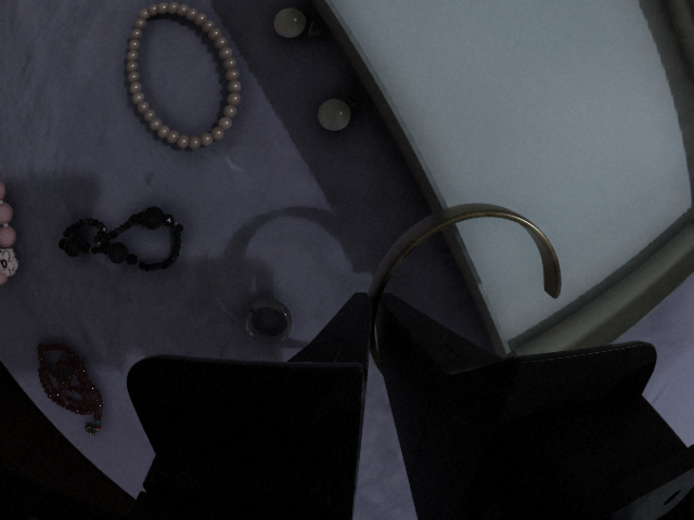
To point right at the pearl earring at pixel (283,25), I need to shift 1.2in left and 3.9in up.
Distance from the fingertips to the small bead bracelet at pixel (225,120): 3.7in.
With the gripper as reference, the ring at pixel (266,339) sits to the left.
The dark red bead necklace at pixel (81,378) is positioned to the gripper's left.
